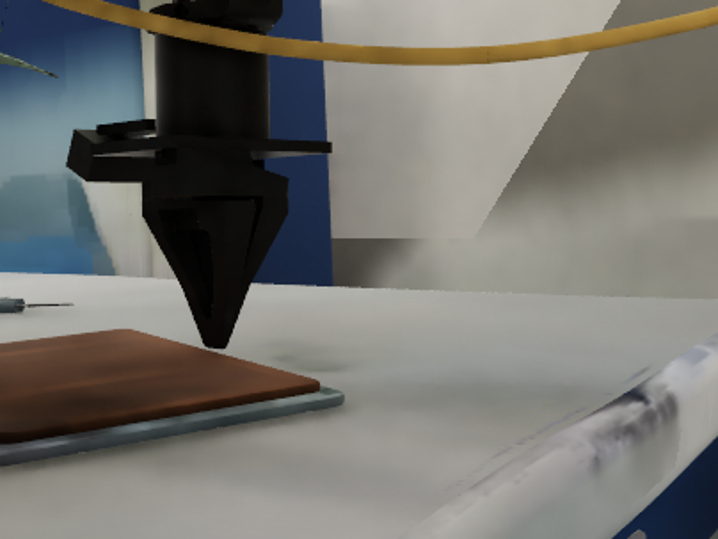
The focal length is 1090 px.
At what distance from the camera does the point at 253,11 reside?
0.506 meters

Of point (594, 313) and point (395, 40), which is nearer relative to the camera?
point (594, 313)

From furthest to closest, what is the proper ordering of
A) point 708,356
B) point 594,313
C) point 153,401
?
point 594,313
point 708,356
point 153,401

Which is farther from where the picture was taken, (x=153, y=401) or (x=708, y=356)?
(x=708, y=356)

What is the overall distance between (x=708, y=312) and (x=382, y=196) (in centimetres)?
77.0

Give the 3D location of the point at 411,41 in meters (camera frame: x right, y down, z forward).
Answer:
(0.066, -0.289, 1.379)

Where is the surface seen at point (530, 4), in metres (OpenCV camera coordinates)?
(0.202, -0.313, 1.294)

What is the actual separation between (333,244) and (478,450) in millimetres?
1096

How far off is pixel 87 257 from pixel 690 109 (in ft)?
2.212

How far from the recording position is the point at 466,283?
54.21 inches

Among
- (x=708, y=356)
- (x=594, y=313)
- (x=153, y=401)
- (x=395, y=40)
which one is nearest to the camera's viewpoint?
(x=153, y=401)

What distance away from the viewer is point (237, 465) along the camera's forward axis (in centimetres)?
37.3

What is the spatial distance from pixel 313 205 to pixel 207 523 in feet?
3.519

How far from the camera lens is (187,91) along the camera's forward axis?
510 millimetres

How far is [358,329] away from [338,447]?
0.886ft

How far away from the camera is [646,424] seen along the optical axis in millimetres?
450

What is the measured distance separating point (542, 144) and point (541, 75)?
82 millimetres

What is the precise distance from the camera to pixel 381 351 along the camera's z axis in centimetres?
58.5

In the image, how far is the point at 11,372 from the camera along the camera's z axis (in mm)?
504

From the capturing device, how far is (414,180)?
1.398 metres

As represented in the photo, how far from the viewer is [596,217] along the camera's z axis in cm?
128.3

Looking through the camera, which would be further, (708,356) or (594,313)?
(594,313)

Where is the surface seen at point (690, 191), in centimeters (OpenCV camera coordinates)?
(36.0, -8.7, 122.5)
